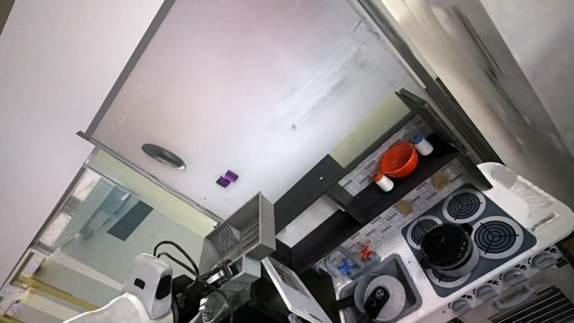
Need depth of the spot at pixel (239,277) from the camera. -> 0.548 m.
Distance of the microwave door at (297,295) from the lens? -> 0.638 m.
whether the red bowl at (398,160) is farther from the viewer than the spot at pixel (177,307)
True or false? -> True.
How far do you reckon the spot at pixel (239,277) is from the black lid at (438,249)? -> 0.496 m.
Has the black lid at (438,249) got more than 0.5 m of space between it and the camera? True or false? -> True.
What depth does the camera see the hob knob at (517,276) at? -> 0.635 m.
Find the real distance, not the image one, between the hob knob at (517,276) and the red bowl at (398,160). -> 0.377 m.
